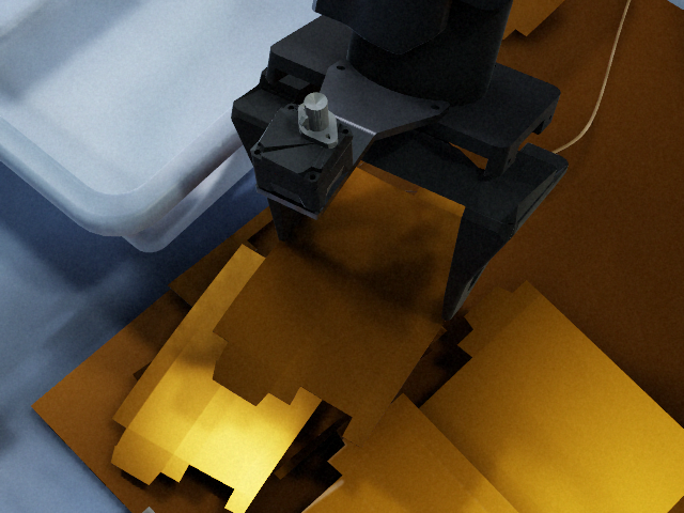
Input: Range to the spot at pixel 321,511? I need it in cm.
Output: 51 cm.
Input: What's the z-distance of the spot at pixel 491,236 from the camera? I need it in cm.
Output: 44 cm.
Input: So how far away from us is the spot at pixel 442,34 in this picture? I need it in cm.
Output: 42 cm.
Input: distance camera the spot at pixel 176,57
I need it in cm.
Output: 68 cm.
